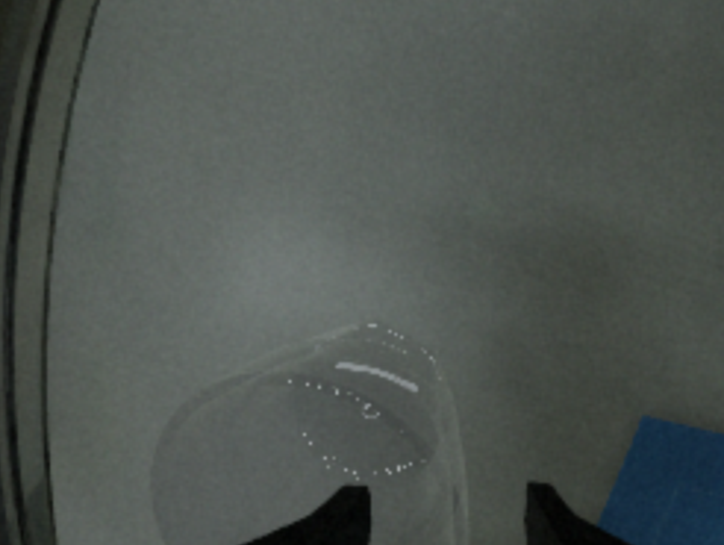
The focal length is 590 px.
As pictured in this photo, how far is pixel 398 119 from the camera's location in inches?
7.97

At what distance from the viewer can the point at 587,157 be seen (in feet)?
0.62

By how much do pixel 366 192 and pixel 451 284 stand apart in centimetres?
4.5

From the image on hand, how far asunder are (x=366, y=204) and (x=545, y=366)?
0.09m

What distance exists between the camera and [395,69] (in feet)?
0.66

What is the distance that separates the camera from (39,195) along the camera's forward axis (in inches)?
10.40

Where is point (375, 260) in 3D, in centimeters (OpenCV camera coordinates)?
(0.5, -0.4, 21.2)

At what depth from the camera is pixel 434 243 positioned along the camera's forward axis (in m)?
0.21

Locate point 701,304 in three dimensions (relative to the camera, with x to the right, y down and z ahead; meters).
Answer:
(0.122, 0.010, 0.187)

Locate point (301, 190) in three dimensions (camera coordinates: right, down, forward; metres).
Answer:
(-0.022, -0.030, 0.214)

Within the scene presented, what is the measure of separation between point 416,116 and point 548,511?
141 mm

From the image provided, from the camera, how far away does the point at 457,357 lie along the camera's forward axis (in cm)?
21.1

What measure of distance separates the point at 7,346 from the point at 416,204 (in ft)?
0.80

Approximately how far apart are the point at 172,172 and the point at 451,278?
4.61 inches

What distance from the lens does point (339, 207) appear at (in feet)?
0.70

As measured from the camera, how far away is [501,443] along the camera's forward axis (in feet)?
0.70

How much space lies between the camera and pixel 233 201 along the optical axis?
221mm

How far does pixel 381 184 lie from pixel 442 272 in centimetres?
3.8
